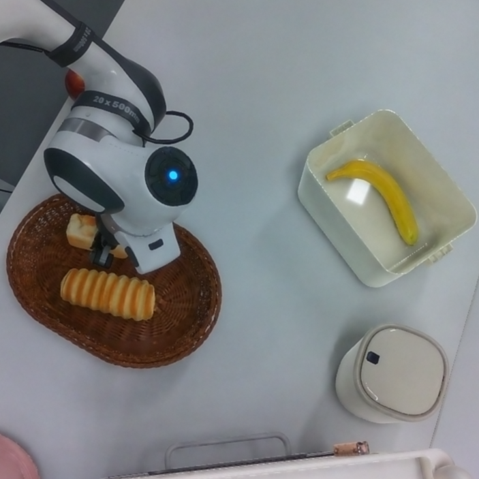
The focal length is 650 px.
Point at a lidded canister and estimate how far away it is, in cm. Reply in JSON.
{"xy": [407, 358], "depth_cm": 93.5}
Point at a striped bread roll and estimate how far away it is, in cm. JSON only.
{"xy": [82, 289], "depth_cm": 102.3}
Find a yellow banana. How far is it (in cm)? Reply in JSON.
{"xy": [405, 221], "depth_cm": 112.1}
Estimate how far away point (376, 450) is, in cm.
102.5
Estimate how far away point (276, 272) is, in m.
1.11
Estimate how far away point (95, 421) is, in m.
1.01
